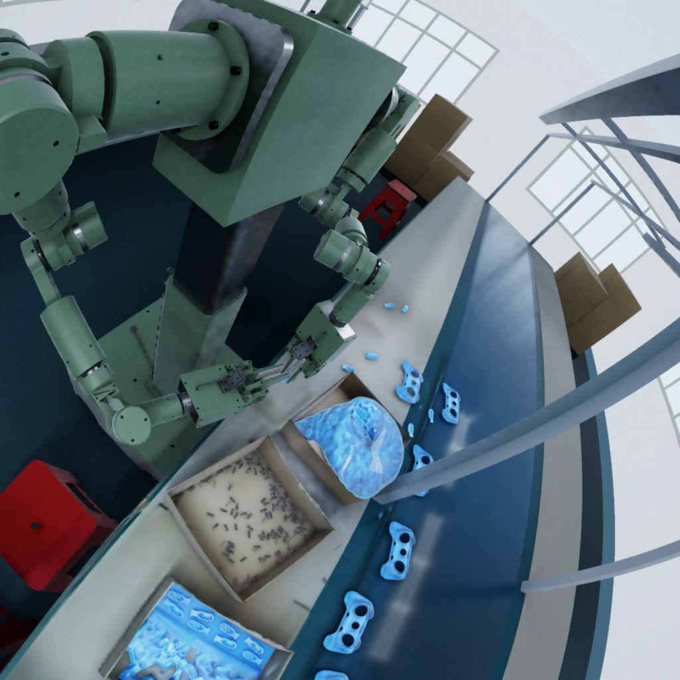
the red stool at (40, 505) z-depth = 22.7 inches
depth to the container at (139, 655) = 13.7 inches
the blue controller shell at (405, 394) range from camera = 40.8 inches
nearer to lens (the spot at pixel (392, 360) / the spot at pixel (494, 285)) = The spot at pixel (392, 360)
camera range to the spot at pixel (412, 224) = 71.6 inches
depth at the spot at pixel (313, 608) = 22.4 inches
